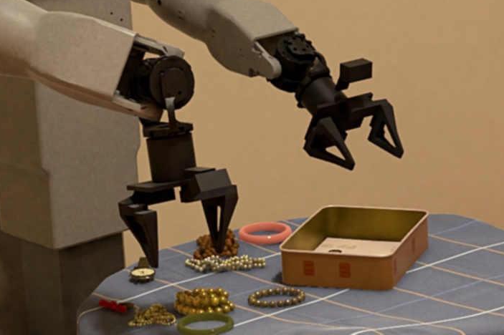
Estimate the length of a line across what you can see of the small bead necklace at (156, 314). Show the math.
Physical size ≈ 4.8 cm
Edge pixels: (134, 315), (172, 314)
Apparent size = √((172 − 134)² + (315 − 314)²) = 38 px
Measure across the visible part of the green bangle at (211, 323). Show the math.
Physical size ≈ 7.1 cm
Edge pixels: (177, 323), (234, 323)
Apparent size = 234 − 177 = 57 px
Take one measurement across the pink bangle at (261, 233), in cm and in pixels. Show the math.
Physical size ≈ 7.5 cm
Edge pixels: (238, 235), (291, 231)
Apparent size = √((291 − 238)² + (235 − 231)²) = 53 px
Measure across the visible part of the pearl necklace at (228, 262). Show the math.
Physical size ≈ 11.2 cm
Edge pixels: (184, 264), (265, 262)
Apparent size = √((265 − 184)² + (264 − 262)²) = 81 px
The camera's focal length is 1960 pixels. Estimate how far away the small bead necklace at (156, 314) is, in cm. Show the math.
Distance from the camera = focal length × physical size / apparent size = 1960 × 4.8 / 38 = 247.6 cm
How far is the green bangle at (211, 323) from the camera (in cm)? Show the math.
Distance from the camera = focal length × physical size / apparent size = 1960 × 7.1 / 57 = 244.1 cm
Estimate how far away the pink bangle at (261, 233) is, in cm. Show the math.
Distance from the camera = focal length × physical size / apparent size = 1960 × 7.5 / 53 = 277.4 cm
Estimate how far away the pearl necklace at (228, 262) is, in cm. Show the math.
Distance from the camera = focal length × physical size / apparent size = 1960 × 11.2 / 81 = 271.0 cm
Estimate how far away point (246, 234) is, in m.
2.763
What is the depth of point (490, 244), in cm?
268.2
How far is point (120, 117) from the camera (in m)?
2.965
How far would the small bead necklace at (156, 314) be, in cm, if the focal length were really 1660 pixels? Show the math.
Distance from the camera = focal length × physical size / apparent size = 1660 × 4.8 / 38 = 209.7 cm
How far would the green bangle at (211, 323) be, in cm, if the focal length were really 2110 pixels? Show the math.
Distance from the camera = focal length × physical size / apparent size = 2110 × 7.1 / 57 = 262.8 cm
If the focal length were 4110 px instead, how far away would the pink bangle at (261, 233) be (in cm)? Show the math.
Distance from the camera = focal length × physical size / apparent size = 4110 × 7.5 / 53 = 581.6 cm
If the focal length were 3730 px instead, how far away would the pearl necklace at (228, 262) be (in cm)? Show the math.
Distance from the camera = focal length × physical size / apparent size = 3730 × 11.2 / 81 = 515.8 cm
